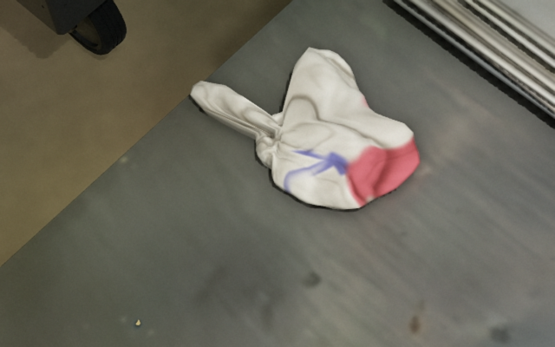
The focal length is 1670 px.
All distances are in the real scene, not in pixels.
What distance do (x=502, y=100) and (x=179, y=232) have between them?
0.321 meters

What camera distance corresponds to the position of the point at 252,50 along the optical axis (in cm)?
159.7

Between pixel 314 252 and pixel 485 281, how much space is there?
152mm

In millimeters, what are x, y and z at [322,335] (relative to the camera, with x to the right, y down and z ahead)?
(38, 139, 1439)

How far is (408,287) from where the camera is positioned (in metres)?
1.454

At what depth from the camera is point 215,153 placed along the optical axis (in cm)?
154.2

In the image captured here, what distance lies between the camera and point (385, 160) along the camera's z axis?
1.507 m

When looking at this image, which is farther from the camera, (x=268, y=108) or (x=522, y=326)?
(x=268, y=108)

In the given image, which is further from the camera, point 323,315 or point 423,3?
point 423,3

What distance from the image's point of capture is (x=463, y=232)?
4.843 ft

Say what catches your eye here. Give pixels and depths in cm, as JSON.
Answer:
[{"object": "white cloth", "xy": [327, 111], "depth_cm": 152.2}]

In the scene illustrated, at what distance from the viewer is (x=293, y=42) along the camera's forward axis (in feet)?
5.242

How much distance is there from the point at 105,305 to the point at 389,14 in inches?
15.58

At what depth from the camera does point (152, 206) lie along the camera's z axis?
1.521 metres

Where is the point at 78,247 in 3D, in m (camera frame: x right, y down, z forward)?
(-0.179, 0.067, 1.506)

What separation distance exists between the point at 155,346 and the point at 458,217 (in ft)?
0.953

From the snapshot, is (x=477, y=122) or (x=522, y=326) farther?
(x=477, y=122)

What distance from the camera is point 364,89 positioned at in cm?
156.3
